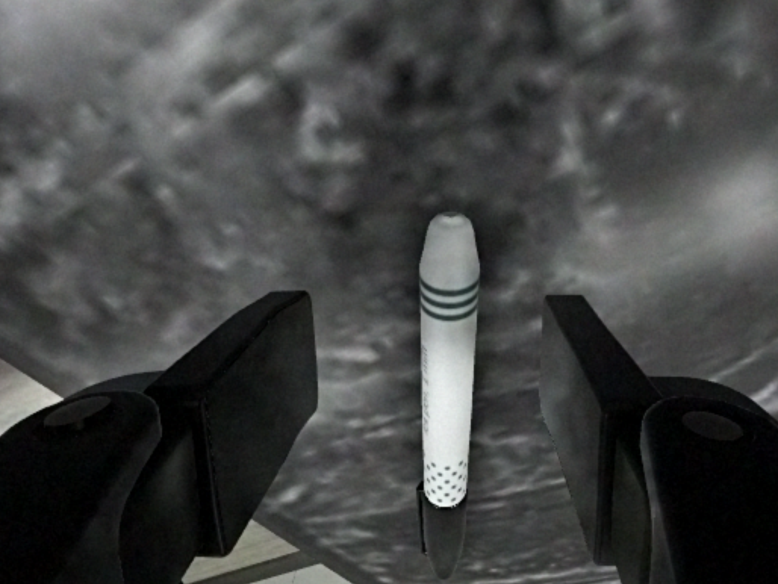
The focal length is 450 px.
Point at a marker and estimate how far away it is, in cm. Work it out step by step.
Position in the image: (451, 329)
Edges: (422, 359), (473, 359)
Size in pixels = 473 − 422 = 51 px
Real size ≈ 1.1 cm
Depth = focal length × real size ÷ size in pixels = 450 × 1.1 ÷ 51 = 9.7 cm
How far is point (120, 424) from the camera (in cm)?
4.0
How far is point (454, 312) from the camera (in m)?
0.086
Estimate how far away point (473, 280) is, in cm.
8.5
